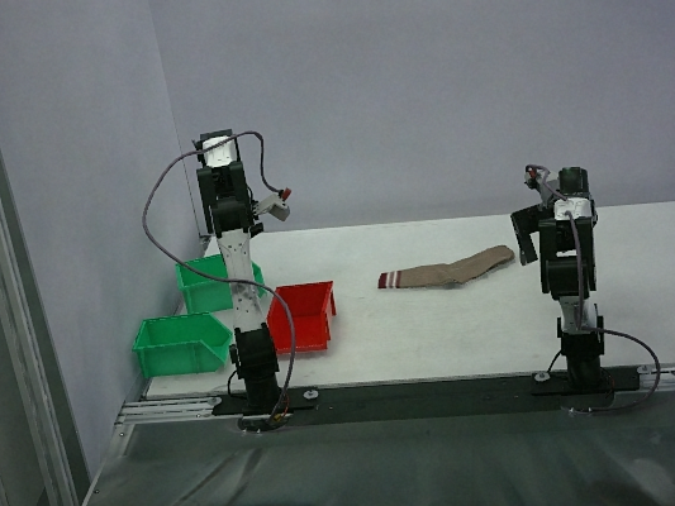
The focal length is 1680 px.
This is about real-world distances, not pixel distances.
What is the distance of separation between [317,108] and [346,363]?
28.64 inches

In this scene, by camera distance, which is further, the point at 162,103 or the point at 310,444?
the point at 162,103

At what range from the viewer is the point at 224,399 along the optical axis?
3271 mm

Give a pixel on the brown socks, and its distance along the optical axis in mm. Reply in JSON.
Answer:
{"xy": [461, 267], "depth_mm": 3605}

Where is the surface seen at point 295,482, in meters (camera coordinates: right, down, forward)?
(-0.074, 0.407, 2.983)

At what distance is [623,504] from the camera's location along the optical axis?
9.136 ft

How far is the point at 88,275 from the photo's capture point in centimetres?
318.1

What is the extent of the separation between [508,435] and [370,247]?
0.873 meters

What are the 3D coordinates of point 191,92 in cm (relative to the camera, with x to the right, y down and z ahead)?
(-33.1, -36.4, 383.0)

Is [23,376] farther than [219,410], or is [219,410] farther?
[219,410]

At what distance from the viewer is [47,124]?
119.68 inches

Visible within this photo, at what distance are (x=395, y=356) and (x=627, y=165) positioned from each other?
0.808 metres

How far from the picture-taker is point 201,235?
13.099 ft

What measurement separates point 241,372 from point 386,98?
0.866 m

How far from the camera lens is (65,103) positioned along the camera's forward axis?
3142mm

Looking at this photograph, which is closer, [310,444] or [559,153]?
[310,444]

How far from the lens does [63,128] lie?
3123 millimetres

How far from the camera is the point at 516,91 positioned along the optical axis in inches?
147.19
